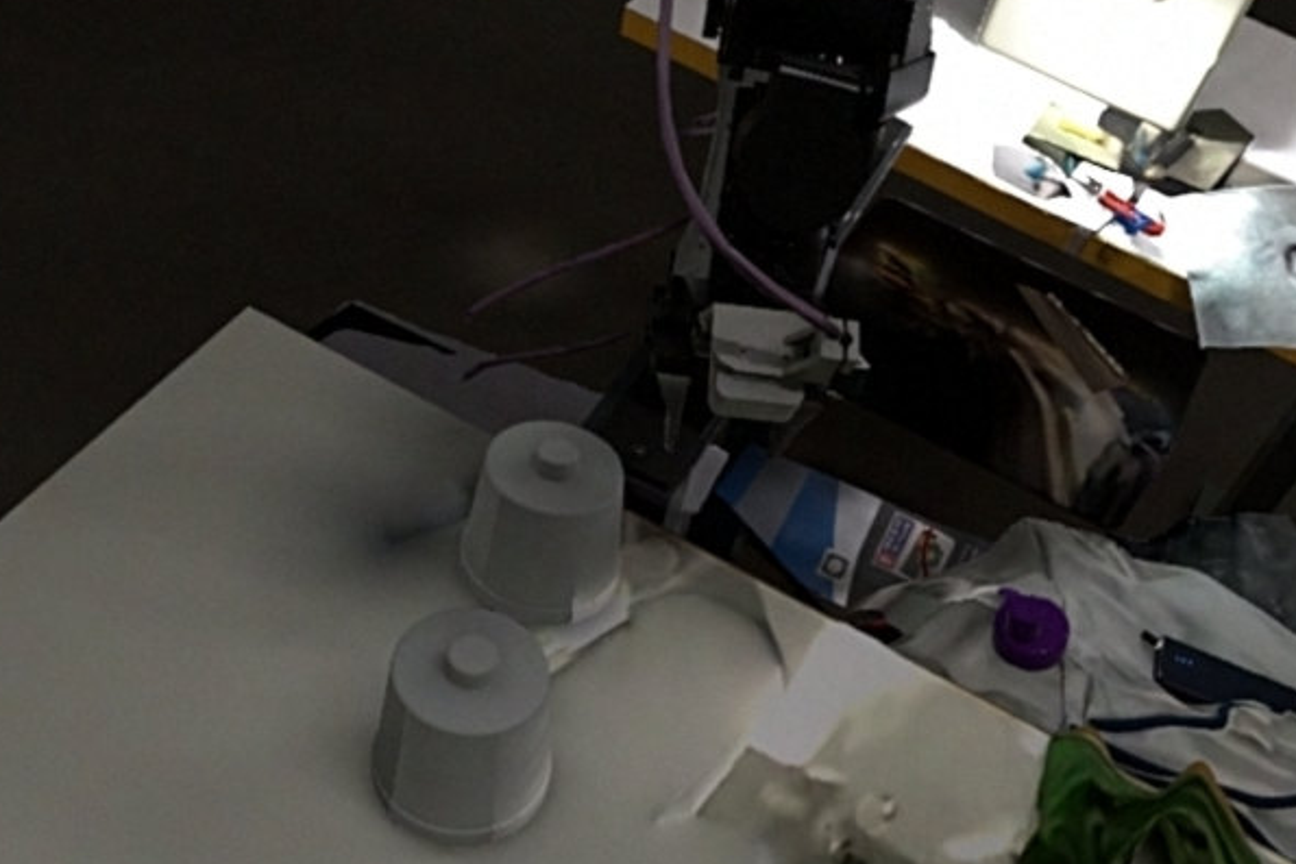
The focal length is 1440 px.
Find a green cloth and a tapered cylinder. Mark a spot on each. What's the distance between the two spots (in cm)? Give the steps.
Green cloth: at (1070, 838), depth ≈ 106.6 cm
Tapered cylinder: at (441, 741), depth ≈ 89.8 cm
Offset across the image ≈ 44.5 cm
Depth offset = 106.6 − 89.8 = 16.8 cm
Total distance = √(offset across the image² + depth offset²) = √(44.5² + 16.8²) = 47.6 cm
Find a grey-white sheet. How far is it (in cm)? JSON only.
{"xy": [1244, 277], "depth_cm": 145.0}
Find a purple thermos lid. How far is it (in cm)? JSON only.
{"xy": [1022, 643], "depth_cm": 122.7}
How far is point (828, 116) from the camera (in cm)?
62.8
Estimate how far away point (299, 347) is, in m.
1.238
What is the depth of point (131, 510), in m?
1.107
